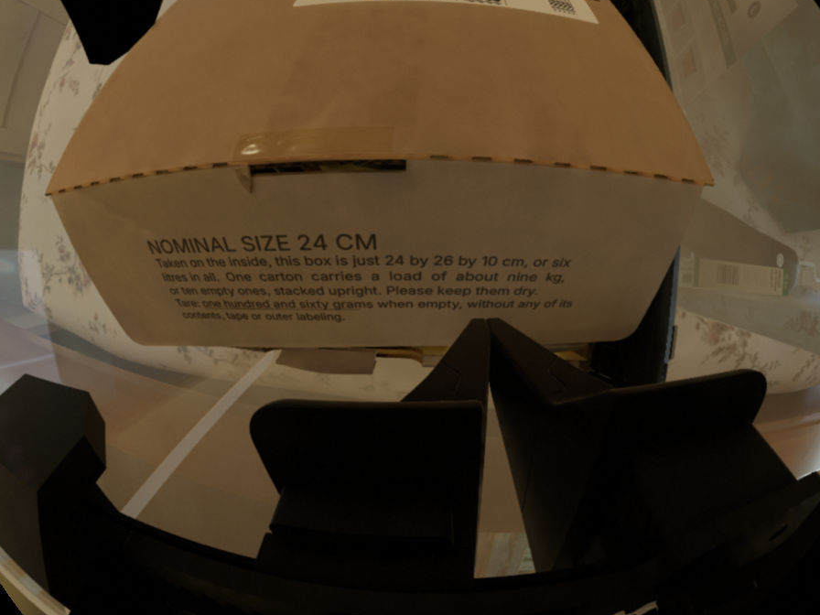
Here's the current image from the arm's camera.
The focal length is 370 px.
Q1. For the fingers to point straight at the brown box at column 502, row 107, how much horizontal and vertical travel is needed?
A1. 0.3 inches right / 2.7 inches up

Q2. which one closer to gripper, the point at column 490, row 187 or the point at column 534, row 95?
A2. the point at column 490, row 187

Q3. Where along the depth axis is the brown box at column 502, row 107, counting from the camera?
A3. 4.4 inches

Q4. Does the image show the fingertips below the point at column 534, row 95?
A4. yes

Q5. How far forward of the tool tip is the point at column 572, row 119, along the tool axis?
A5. 1.1 inches

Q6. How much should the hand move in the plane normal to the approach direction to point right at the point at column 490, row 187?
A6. 0.1 inches right / 1.7 inches up

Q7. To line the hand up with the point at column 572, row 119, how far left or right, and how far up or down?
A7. 1.3 inches right / 2.6 inches up

